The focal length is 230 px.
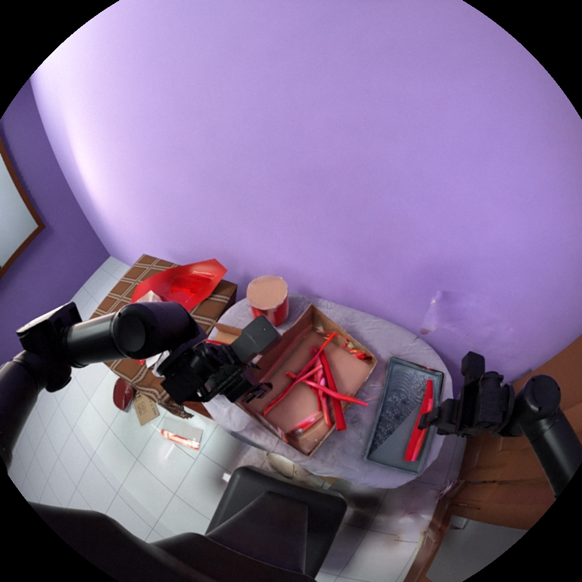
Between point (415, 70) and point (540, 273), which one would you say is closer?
point (415, 70)

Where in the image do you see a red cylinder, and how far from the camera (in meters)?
(261, 298), 0.716 meters

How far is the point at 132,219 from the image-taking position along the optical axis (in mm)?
1147

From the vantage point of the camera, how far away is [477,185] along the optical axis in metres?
0.333

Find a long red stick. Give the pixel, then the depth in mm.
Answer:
[273,403], 591 mm

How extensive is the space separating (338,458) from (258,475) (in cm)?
41.8

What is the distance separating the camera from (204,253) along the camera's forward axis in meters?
1.023

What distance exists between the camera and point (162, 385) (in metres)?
0.271

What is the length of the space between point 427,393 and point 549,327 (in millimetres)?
491

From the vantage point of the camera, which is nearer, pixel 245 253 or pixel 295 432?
pixel 295 432

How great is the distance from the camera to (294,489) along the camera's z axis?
651 mm

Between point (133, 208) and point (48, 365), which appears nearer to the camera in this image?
point (48, 365)

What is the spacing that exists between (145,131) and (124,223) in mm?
900

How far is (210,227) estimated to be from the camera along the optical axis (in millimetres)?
856

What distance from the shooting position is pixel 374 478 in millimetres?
443

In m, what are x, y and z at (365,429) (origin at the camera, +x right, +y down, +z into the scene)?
(0.204, 0.380, 0.536)

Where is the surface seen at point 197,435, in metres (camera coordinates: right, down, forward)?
(-0.485, 0.747, 0.980)

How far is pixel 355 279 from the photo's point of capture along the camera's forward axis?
2.344 feet

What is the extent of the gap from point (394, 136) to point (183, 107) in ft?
1.901
